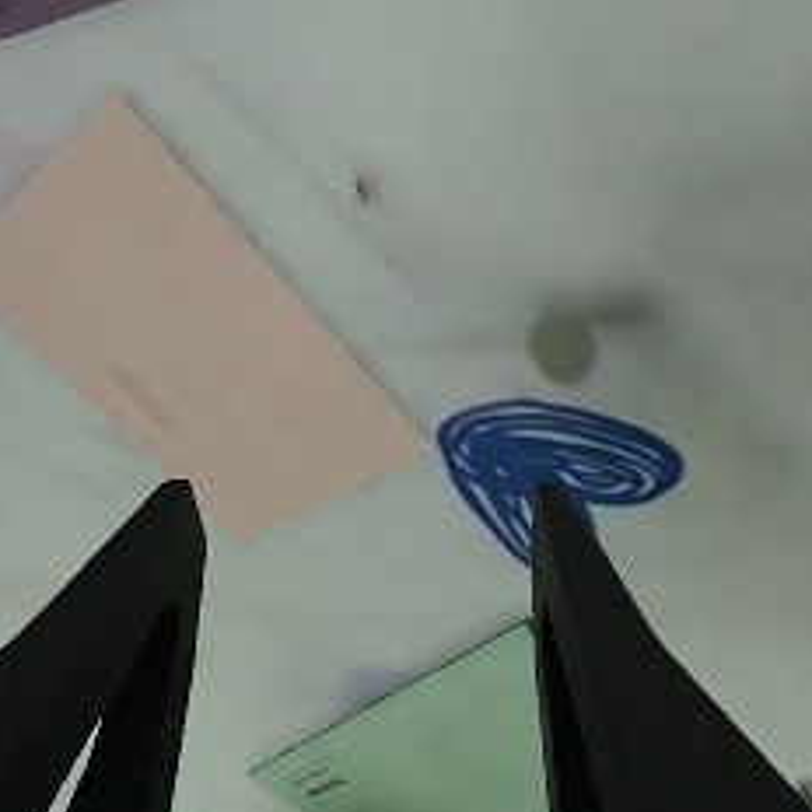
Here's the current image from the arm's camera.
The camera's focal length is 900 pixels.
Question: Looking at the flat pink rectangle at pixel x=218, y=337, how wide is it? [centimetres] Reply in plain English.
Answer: The real width of the flat pink rectangle at pixel x=218, y=337 is roughly 14.0 centimeters.

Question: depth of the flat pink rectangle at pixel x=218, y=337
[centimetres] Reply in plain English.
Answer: The camera sees the flat pink rectangle at pixel x=218, y=337 at a depth of 29.3 centimeters.

